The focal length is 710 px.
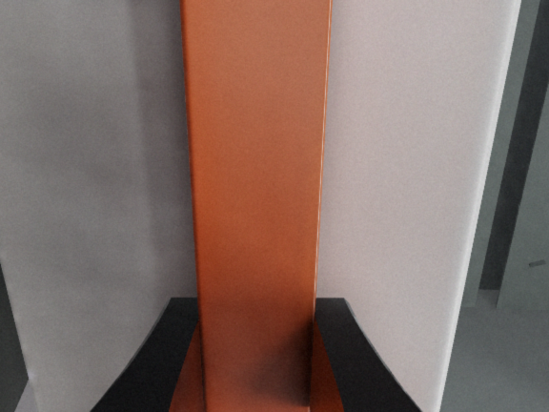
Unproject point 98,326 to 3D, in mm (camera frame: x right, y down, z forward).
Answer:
(-40, 27, 160)

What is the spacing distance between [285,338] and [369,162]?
0.120ft

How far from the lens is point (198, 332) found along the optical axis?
12.2 centimetres

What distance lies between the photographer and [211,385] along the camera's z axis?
0.423 ft

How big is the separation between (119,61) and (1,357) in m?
0.78

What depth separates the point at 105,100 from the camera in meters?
0.13

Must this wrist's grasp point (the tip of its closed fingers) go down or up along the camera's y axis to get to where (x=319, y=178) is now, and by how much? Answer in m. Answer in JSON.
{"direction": "up", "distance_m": 0.030}

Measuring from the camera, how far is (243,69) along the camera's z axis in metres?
0.10

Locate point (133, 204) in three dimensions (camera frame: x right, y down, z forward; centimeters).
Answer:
(-2.8, 0.0, 14.2)

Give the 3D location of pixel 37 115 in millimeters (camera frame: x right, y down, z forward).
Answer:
(-44, -17, 132)

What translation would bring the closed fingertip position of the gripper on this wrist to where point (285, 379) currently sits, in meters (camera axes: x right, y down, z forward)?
(0.005, 0.006, -0.005)

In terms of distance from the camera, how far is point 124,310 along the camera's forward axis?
0.515 ft

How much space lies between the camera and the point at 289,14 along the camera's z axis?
9.5cm

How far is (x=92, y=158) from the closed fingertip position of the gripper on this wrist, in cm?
4.7

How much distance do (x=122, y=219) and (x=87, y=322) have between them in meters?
0.03

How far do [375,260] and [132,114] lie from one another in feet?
0.19

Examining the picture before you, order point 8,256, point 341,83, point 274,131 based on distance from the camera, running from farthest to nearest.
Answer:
1. point 8,256
2. point 341,83
3. point 274,131

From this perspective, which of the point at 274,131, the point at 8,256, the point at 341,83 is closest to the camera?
the point at 274,131

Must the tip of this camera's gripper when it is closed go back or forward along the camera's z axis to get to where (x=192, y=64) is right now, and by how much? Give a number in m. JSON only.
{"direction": "back", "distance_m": 0.041}

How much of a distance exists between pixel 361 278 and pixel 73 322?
65 millimetres

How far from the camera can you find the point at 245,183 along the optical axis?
10.8 centimetres

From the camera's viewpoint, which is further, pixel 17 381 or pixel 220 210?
pixel 17 381

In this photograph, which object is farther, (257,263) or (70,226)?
(70,226)

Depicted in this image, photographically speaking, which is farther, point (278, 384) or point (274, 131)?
point (278, 384)

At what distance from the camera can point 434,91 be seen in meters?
0.13

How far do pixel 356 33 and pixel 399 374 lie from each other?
0.268 ft

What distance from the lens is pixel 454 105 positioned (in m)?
0.13
